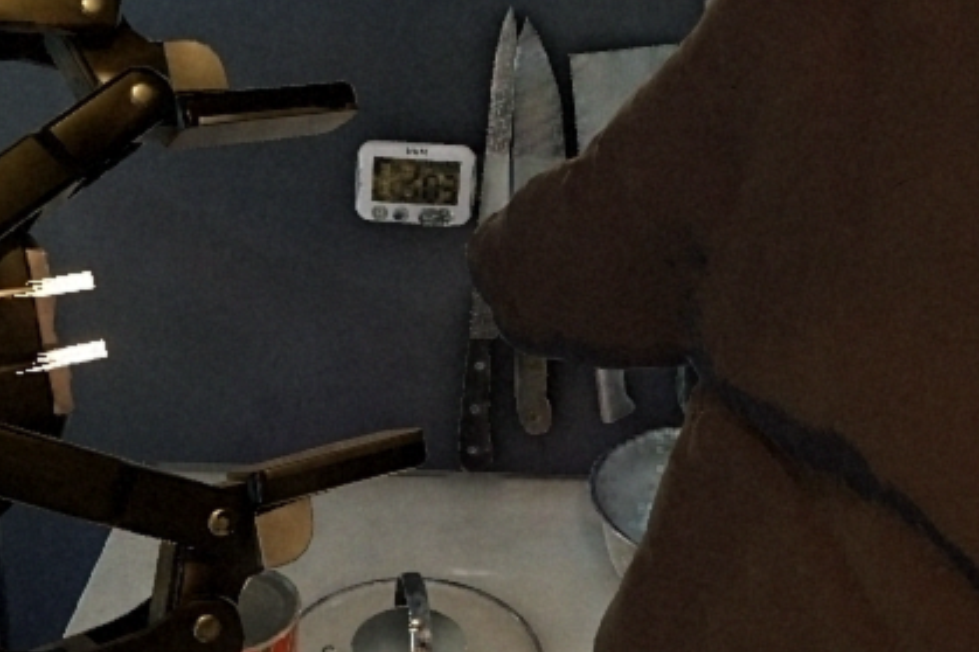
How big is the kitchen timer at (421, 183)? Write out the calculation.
Real size ≈ 8.5 cm
Edge pixels: (355, 179), (474, 187)
Size in pixels = √((474 - 355)² + (187 - 179)²) = 119 px
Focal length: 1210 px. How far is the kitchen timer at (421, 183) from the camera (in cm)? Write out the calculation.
Depth = focal length · real size / size in pixels = 1210 · 8.5 / 119 = 86.4 cm
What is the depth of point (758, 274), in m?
0.222
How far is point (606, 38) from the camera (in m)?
0.878
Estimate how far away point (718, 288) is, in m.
0.234
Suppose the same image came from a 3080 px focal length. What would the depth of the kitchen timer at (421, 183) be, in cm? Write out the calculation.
Depth = focal length · real size / size in pixels = 3080 · 8.5 / 119 = 220.0 cm
